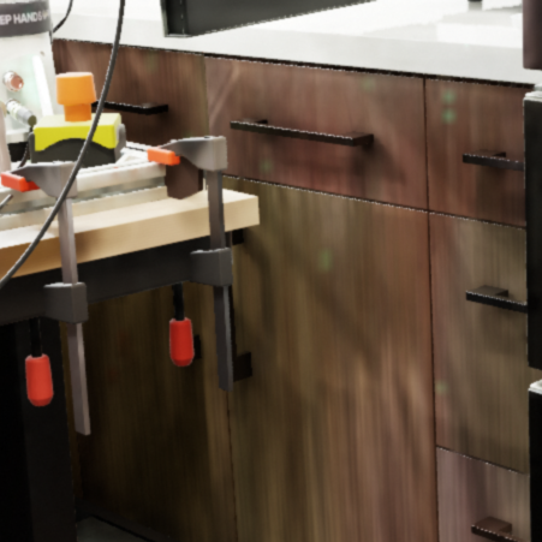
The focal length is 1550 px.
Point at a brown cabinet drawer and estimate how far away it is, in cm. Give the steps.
Location: (359, 158)
Endpoints: (311, 188), (323, 65)
Apparent size = √((323 - 311)² + (188 - 65)²) = 124 px
Actual size ≈ 15.7 cm
Distance from the camera = focal length · actual size / apparent size = 1550 · 15.7 / 124 = 196.2 cm
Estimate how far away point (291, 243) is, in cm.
196.1
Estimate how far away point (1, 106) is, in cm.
156.8
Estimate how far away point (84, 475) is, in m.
2.44
